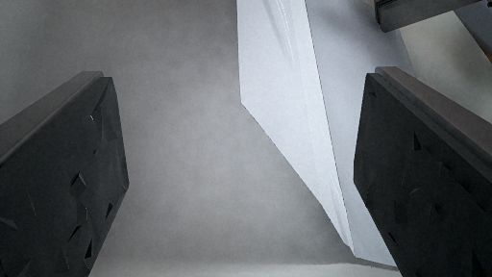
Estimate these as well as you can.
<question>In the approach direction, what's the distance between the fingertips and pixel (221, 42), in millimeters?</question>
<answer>Roughly 112 millimeters</answer>
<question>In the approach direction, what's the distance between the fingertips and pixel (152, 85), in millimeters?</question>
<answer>Roughly 70 millimeters</answer>
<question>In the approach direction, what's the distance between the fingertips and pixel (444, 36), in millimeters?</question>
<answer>Roughly 306 millimeters</answer>
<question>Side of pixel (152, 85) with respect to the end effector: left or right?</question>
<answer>Left</answer>
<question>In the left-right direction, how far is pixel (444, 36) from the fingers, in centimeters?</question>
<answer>20.0 centimeters to the right</answer>
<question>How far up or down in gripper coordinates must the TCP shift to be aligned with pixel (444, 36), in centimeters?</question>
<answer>3.9 centimeters down</answer>
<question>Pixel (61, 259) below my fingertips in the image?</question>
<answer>Yes</answer>
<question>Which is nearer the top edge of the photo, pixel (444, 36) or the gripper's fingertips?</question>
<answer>Pixel (444, 36)</answer>
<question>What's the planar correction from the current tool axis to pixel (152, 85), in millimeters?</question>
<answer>32 millimeters to the left, 12 millimeters down</answer>
